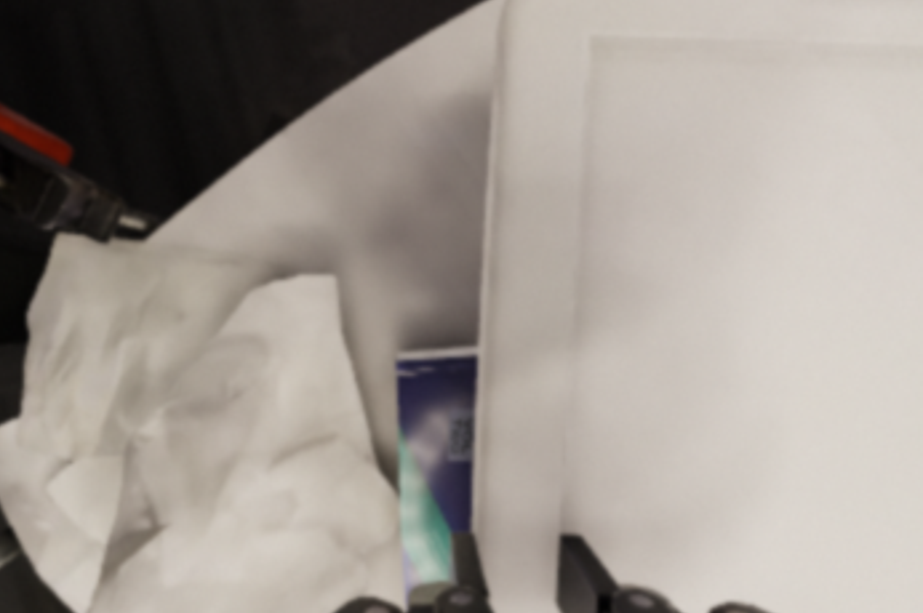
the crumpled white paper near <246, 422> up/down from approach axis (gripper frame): 0.016 m up.
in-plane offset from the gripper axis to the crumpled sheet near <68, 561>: 0.230 m to the left, 0.067 m down.
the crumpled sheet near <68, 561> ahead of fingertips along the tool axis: 0.144 m.
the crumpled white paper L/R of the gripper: Left.
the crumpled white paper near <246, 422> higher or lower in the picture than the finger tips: Higher.
